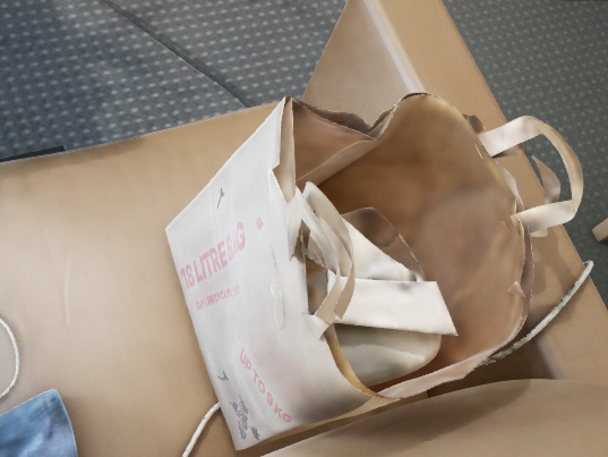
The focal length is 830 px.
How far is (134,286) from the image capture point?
3.401 feet

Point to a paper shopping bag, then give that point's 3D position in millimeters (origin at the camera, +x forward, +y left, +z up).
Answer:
(414, 152), at (920, -122, 83)

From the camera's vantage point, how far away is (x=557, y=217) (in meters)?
0.825

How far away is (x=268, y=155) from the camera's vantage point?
0.763m

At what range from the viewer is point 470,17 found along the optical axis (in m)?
2.074

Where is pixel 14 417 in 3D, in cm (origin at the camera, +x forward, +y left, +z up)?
(93.9, 33.1, -21.6)

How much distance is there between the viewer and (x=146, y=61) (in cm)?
176.5

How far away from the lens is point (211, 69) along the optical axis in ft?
5.909

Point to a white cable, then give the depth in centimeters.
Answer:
(195, 436), 98.1 centimeters

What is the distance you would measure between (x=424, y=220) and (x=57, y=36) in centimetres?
108.9

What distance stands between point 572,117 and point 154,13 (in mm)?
1012

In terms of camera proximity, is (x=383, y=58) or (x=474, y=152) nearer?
(x=474, y=152)

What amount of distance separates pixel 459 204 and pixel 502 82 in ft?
3.902

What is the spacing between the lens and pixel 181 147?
1.171 metres

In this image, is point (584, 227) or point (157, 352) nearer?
point (157, 352)

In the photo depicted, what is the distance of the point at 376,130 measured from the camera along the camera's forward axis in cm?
82.5

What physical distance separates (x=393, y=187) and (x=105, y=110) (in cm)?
89.6

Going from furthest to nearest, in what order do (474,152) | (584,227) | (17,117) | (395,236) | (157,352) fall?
(584,227)
(17,117)
(157,352)
(395,236)
(474,152)

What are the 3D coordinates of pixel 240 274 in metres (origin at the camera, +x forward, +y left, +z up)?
(0.831, 0.064, -0.047)
